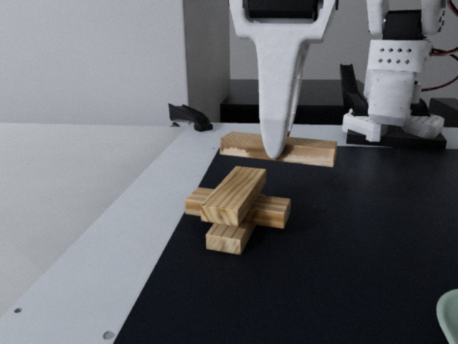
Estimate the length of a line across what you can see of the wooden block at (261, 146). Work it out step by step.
True size ≈ 6.4 cm
Edges: (219, 142), (335, 154)
Size in pixels = √((335 - 219)² + (154 - 142)²) = 117 px
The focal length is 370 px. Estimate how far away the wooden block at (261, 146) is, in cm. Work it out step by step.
Depth = focal length · true size / size in pixels = 370 · 6.4 / 117 = 20.2 cm
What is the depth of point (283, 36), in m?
0.17
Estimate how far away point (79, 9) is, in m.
0.50
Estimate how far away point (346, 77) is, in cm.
53.6
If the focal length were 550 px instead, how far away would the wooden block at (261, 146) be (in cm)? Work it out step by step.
Depth = focal length · true size / size in pixels = 550 · 6.4 / 117 = 30.1 cm
